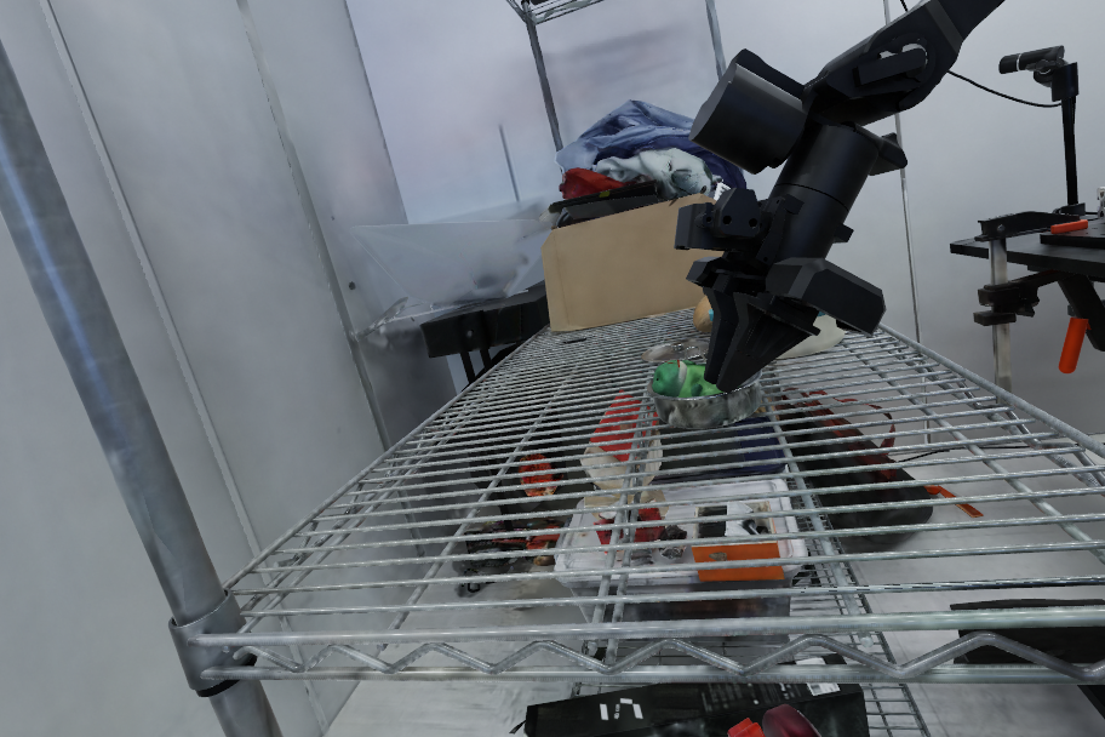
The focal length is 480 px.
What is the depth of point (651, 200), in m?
1.031
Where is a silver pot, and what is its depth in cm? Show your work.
Location: (705, 417)
Endpoints: (655, 406), (761, 396)
Apparent span = √((761 − 655)² + (406 − 396)²) = 106 px
True span ≈ 8.8 cm
Distance from the camera = focal length × true span / apparent span = 480 × 8.8 / 106 = 39.8 cm
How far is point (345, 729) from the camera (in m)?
1.046
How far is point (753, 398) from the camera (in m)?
0.395
